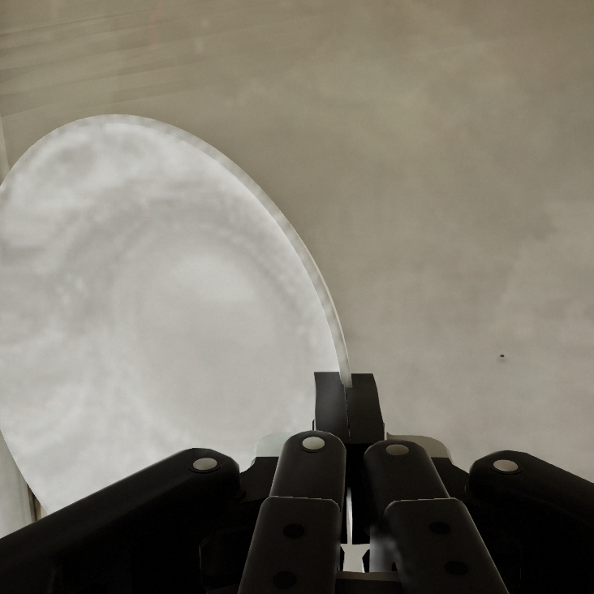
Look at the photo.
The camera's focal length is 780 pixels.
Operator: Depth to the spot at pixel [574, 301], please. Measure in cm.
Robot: It's 24.1 cm away.
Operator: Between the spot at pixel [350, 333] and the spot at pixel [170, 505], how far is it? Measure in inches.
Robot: Just about 5.8 in.
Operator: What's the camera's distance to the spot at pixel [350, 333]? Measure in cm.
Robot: It's 26.6 cm away.
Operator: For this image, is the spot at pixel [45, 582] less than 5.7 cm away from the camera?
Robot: no
